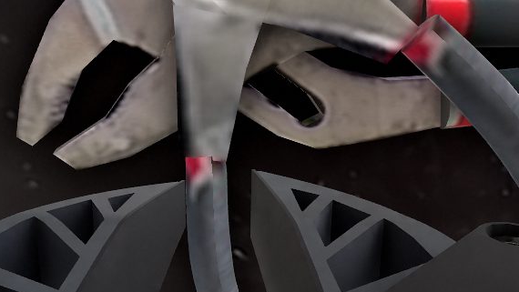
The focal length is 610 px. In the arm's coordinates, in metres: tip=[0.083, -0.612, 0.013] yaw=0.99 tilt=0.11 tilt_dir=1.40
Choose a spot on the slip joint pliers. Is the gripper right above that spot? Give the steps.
Slip joint pliers: at (494, 115)
Spot straight below the gripper: (209, 177)
Gap right in the image: about 0.066 m
Gap up in the image: about 0.016 m
Image right, in the arm's axes = (cos(yaw), sin(yaw)) = (cos(0.99), sin(0.99)) = (0.549, 0.836)
Image up, in the arm's axes = (-sin(yaw), cos(yaw)) = (-0.836, 0.549)
Move = gap right * image right + gap up * image up = 0.066 * (0.549, 0.836) + 0.016 * (-0.836, 0.549) = (0.023, 0.064) m
Target = tip + move = (0.083, -0.612) + (0.023, 0.064) = (0.106, -0.548) m
Length of the move = sqrt(0.023^2 + 0.064^2) = 0.068 m
Lined up (within 0.02 m)? 0.068 >= 0.02, so no
